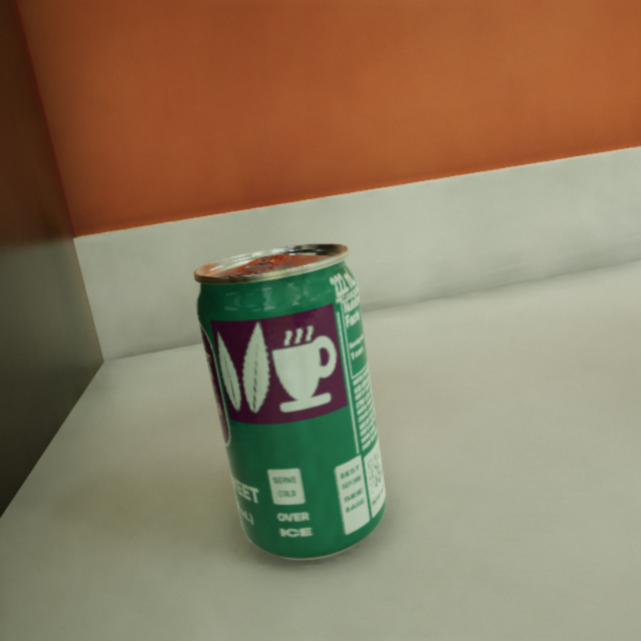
Distance of pixel (624, 373) from the lens in inches? Leave out the unit.
12.4
I want to know how far the green soda can @ (335, 490) is from the camera. In inches, please. Leave out the unit.
7.6
Is pixel (481, 561) in excess of 15 inches from the lens?
no
Can you tell how far pixel (527, 527) is from the camera in inches? Leave out the unit.
8.0
How far does pixel (222, 534) lie from the point of view of this shot in inches? Leave out the unit.
8.9
